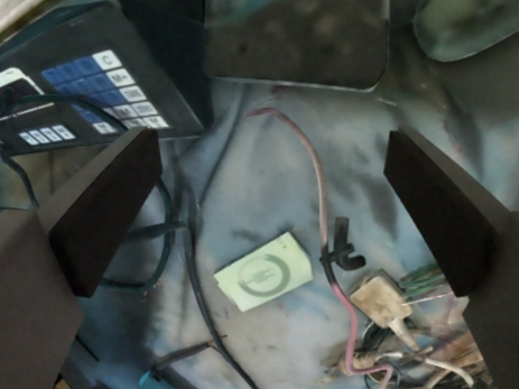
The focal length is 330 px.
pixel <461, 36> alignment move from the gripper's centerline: 0.093 m to the right, 0.032 m up
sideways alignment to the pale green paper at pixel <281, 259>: 0.005 m to the right
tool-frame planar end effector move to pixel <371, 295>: 0.060 m to the right, 0.120 m down
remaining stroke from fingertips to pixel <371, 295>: 0.058 m
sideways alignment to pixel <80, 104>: 0.103 m to the left
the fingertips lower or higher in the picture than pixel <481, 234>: higher
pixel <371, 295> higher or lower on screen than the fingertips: lower
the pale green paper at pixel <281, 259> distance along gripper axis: 0.080 m
